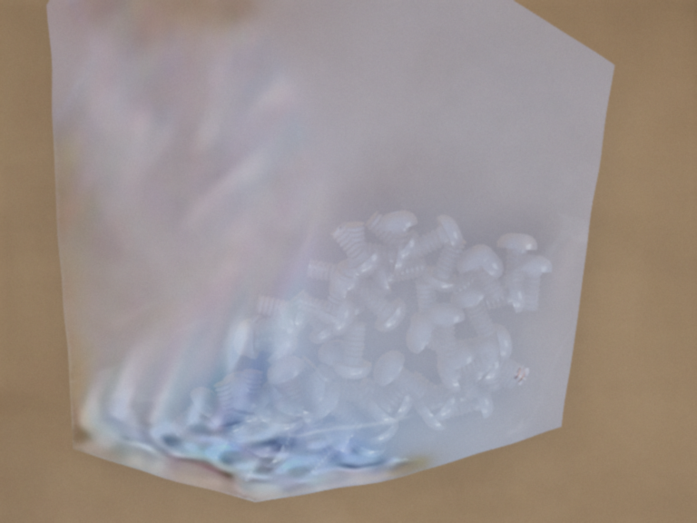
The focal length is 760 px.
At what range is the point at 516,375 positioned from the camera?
0.347 feet

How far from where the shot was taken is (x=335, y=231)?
0.102 meters
